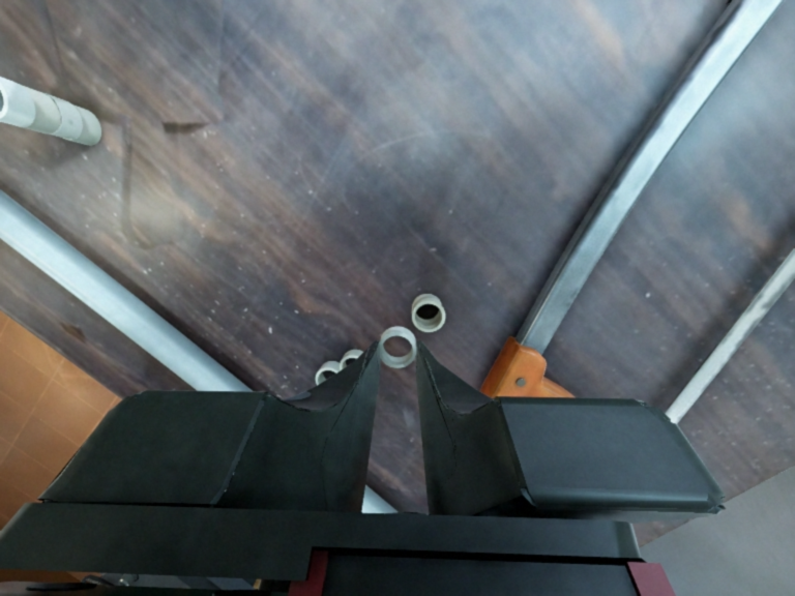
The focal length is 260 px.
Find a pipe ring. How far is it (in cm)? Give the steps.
Location: (400, 331)
Edges: (397, 326), (397, 368)
Size in pixels = 368 - 326 = 42 px
Real size: about 2.3 cm
Depth = focal length * real size / size in pixels = 260 * 2.3 / 42 = 14.2 cm
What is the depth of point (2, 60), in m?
0.163
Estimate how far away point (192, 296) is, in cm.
19.5
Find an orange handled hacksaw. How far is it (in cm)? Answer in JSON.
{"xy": [686, 96], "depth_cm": 13.2}
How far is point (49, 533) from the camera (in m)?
0.023
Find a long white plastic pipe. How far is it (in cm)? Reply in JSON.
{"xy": [189, 364], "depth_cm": 18.7}
